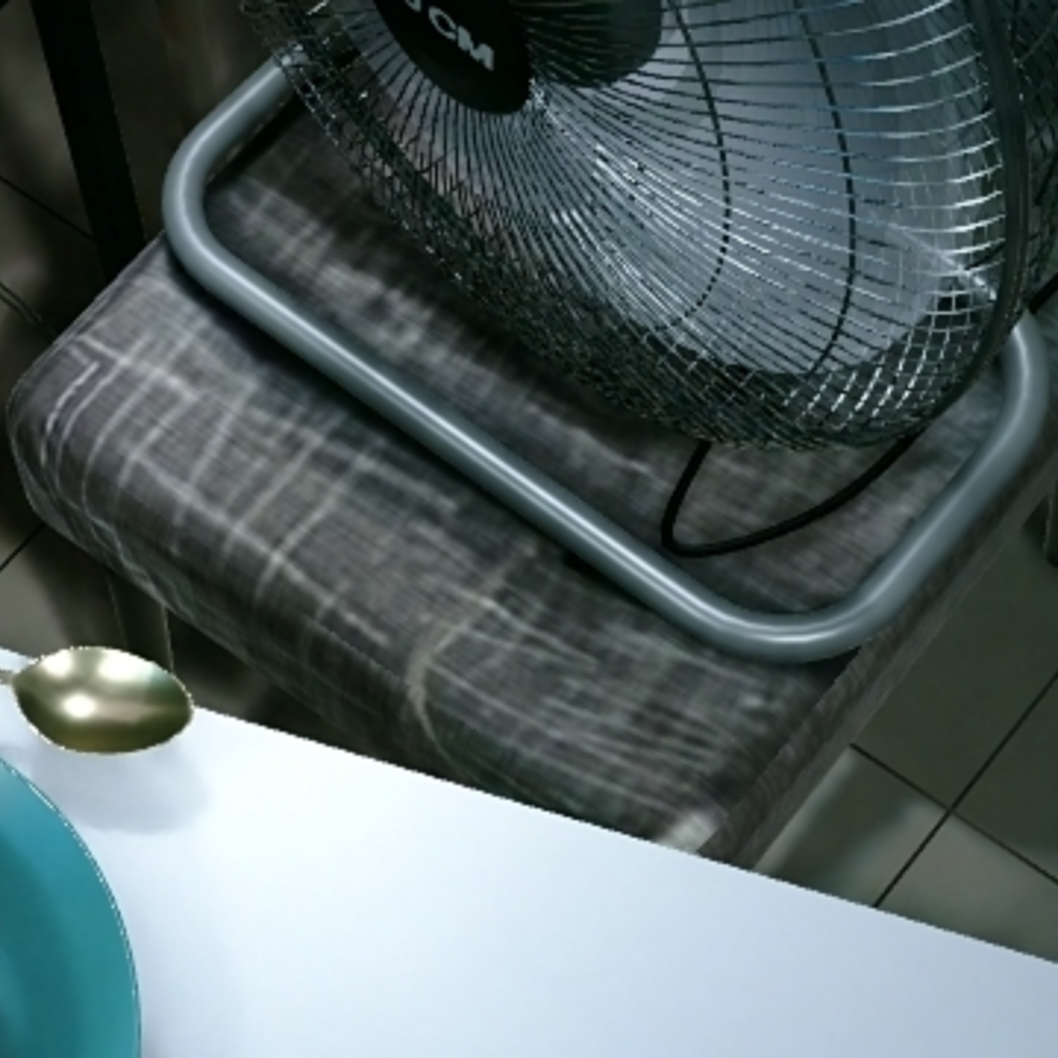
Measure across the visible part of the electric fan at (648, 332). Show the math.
True size ≈ 37.5 cm
Opposite edges: (265, 332), (1040, 332)
Apparent size = 1040 - 265 = 775 px
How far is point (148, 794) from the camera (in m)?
0.922
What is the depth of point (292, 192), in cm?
140.8
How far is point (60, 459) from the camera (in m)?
1.364
